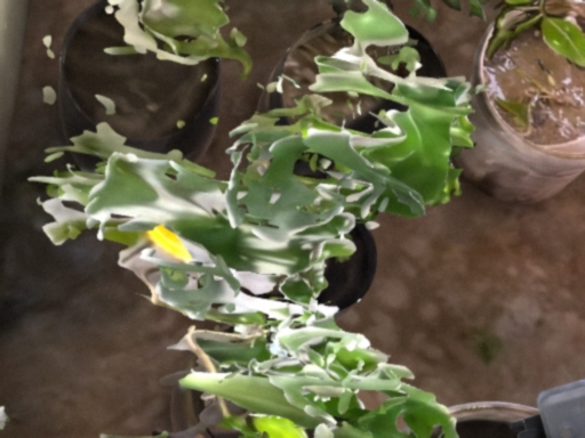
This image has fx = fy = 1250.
1. Say the depth of the leafy potted plant at column 209, row 244. I need it in inches.
25.3in
2. distance from camera to the spot at pixel column 286, row 61? I need it in inches.
39.4in
3. Determine whether the spot at pixel column 299, row 388 is located at a distance greater than 10in from the camera. Return a boolean.
true
4. closest to cam between the spot at pixel column 274, row 256 and the spot at pixel column 509, row 196?
the spot at pixel column 274, row 256
